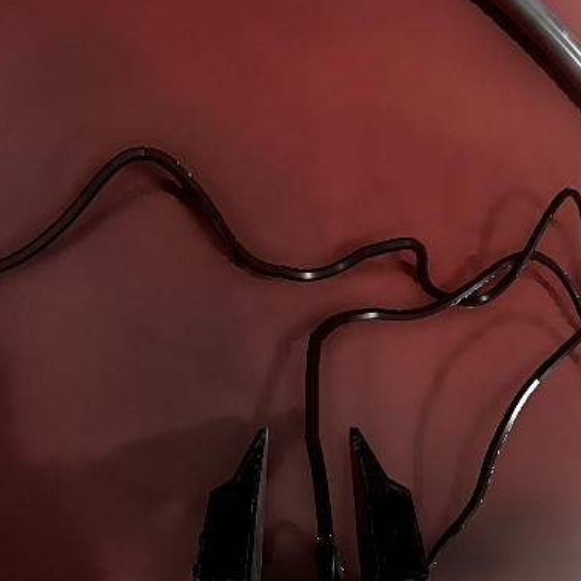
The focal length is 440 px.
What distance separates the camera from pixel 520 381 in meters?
0.192

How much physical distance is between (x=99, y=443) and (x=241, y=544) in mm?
67

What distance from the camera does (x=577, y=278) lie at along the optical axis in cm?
21.9

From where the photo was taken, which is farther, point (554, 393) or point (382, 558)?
point (554, 393)

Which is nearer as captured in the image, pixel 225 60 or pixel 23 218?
pixel 23 218

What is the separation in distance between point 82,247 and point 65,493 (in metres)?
0.084

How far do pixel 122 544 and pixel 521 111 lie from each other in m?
0.295

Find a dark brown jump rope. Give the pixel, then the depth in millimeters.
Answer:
(332,577), 99 millimeters

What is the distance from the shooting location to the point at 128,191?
0.481ft

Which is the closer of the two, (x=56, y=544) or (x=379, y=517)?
(x=379, y=517)

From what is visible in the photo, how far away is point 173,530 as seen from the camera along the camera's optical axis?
0.438 ft

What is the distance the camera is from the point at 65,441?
0.127 meters

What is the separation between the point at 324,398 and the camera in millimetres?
159

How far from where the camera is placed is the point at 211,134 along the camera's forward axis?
16.0 cm

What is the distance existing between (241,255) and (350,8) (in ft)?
0.490

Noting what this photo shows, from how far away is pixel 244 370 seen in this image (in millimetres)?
151

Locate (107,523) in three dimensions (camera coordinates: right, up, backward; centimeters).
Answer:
(-6.3, -7.9, -12.7)

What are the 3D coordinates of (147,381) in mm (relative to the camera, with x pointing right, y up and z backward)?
(-48, -30, -140)
